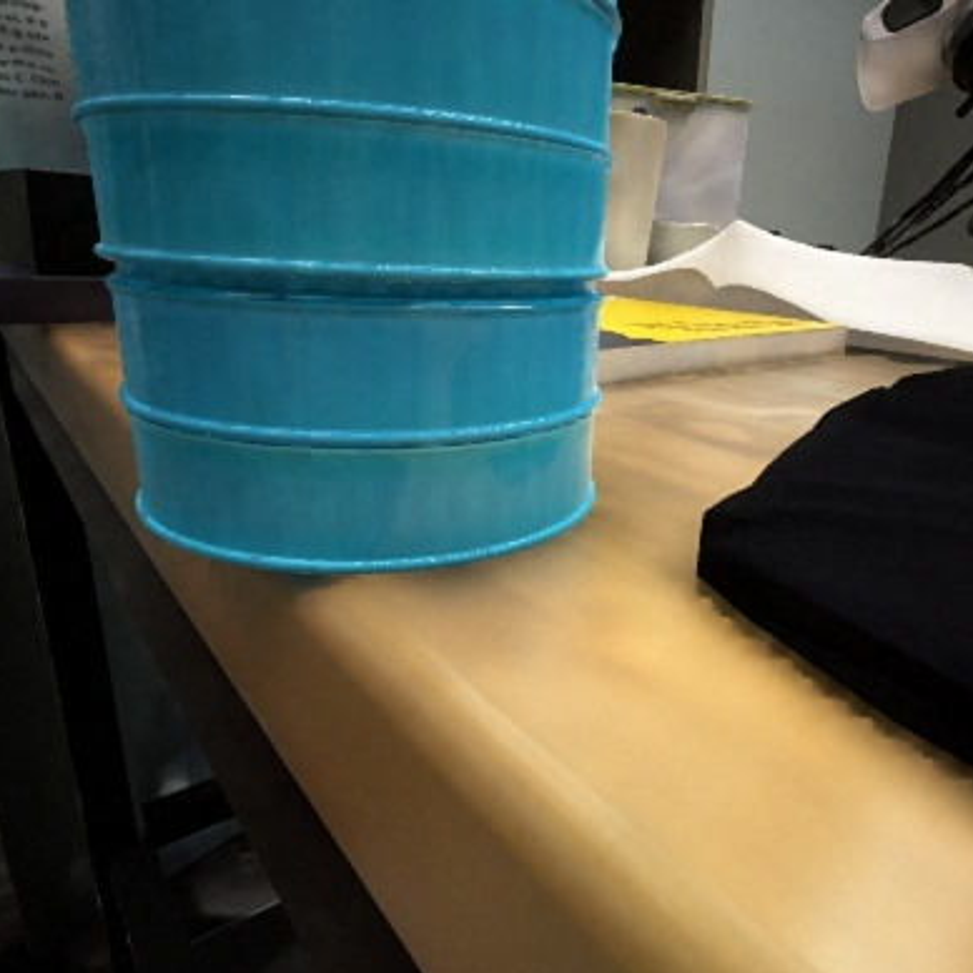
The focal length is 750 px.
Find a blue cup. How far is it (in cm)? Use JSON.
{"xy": [357, 184], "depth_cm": 8.0}
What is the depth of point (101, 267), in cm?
30.2
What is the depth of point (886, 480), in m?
0.116
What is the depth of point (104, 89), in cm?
8.3
